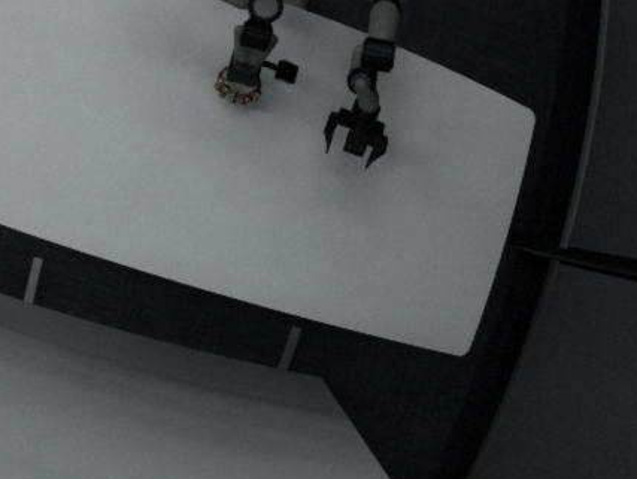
(1) Of the surface at (x=208, y=312) and the surface at (x=367, y=209), which one is farther from the camera?
Solution: surface at (x=208, y=312)
(2) Compute the depth difference, the surface at (x=405, y=252) minus the surface at (x=334, y=114). (in m)
Solution: 0.22
(3) Where along the depth axis is the surface at (x=51, y=388), counting from the camera, in m?
Solution: 1.13
(4) Can you tell how far the surface at (x=209, y=88) is from the camera, in m?
Solution: 1.10
(5) Depth estimate for the surface at (x=501, y=142), please. (in m)
Solution: 1.30
